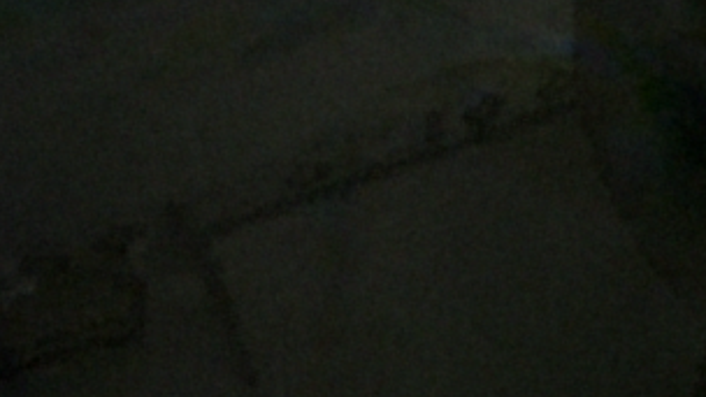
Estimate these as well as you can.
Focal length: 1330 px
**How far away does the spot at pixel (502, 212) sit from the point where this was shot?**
21.9 centimetres

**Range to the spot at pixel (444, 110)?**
22.9 centimetres

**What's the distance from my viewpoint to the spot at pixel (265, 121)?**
22.9 centimetres

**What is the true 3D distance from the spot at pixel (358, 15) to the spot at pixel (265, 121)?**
2.7 centimetres

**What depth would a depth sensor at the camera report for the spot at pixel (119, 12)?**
24.2 centimetres

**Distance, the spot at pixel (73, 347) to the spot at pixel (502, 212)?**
7.3 centimetres

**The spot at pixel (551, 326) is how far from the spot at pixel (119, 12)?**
9.6 centimetres

